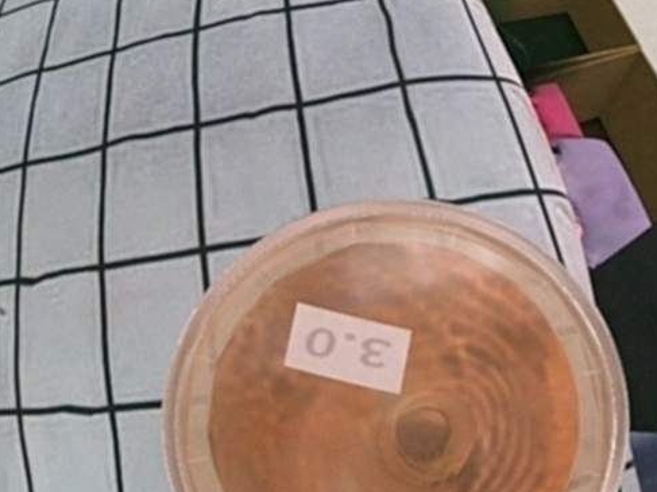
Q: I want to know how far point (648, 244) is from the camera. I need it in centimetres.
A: 29.1
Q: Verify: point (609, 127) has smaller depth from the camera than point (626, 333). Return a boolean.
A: False
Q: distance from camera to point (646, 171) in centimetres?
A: 66.1
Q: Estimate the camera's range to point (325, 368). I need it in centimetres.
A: 8.8
